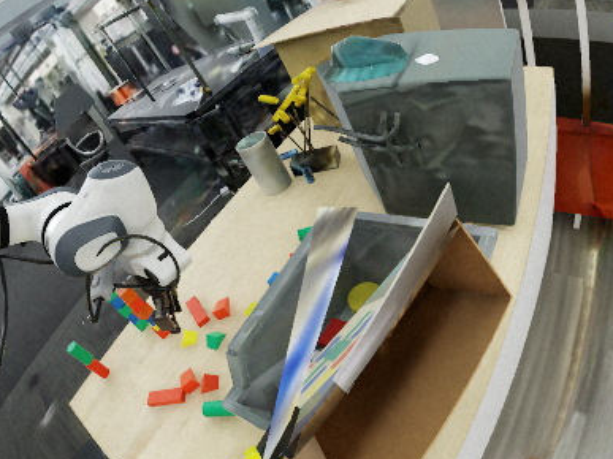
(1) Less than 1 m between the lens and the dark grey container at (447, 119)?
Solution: Yes
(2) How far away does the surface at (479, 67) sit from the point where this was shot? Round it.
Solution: Roughly 0.51 m.
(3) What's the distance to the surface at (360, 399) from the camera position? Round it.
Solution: Depth: 0.41 m.
